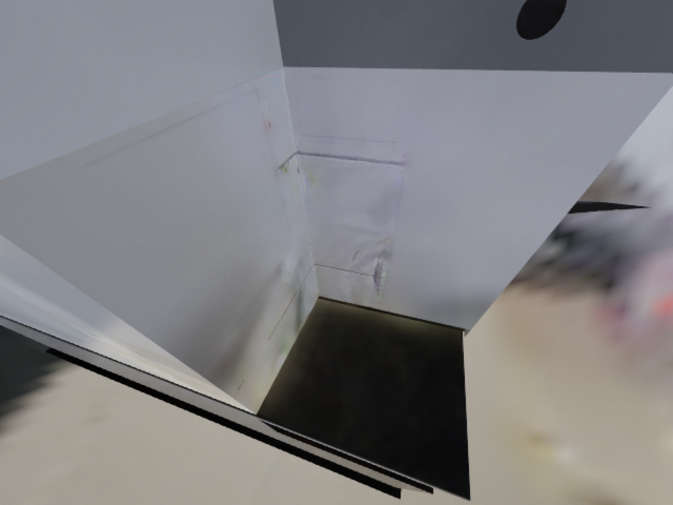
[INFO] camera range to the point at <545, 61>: 21 centimeters
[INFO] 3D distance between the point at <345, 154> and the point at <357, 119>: 5 centimeters
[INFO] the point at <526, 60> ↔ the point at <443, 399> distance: 53 centimeters
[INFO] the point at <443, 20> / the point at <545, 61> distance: 10 centimeters
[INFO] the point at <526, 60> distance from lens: 21 centimeters
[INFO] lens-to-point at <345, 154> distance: 32 centimeters
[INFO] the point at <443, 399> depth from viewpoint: 48 centimeters
